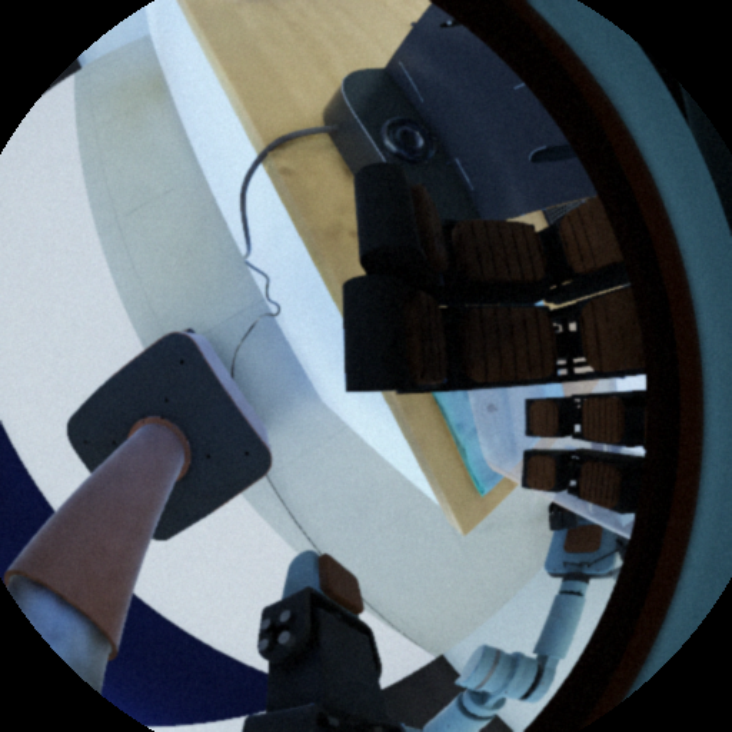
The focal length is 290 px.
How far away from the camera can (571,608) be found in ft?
0.68

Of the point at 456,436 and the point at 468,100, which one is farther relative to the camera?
the point at 456,436

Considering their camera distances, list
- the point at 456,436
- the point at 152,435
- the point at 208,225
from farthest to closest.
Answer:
1. the point at 208,225
2. the point at 152,435
3. the point at 456,436

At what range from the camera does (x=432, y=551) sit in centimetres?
138.6

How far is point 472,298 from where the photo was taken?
7.4 cm

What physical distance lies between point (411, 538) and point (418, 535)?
43 mm

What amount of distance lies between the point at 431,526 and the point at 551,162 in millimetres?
1587

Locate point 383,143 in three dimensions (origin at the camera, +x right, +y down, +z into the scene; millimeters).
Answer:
(13, -165, 172)

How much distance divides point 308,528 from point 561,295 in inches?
50.72

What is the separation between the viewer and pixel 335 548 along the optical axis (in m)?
1.16

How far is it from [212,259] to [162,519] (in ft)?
2.83

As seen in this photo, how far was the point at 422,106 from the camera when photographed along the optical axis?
17.3 centimetres

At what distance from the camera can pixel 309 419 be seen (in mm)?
1063

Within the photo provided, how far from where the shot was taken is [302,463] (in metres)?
1.07

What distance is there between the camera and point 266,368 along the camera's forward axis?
38.85 inches

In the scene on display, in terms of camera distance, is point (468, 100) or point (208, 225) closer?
point (468, 100)

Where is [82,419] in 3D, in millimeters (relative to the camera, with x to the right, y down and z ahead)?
(-781, 148, 520)
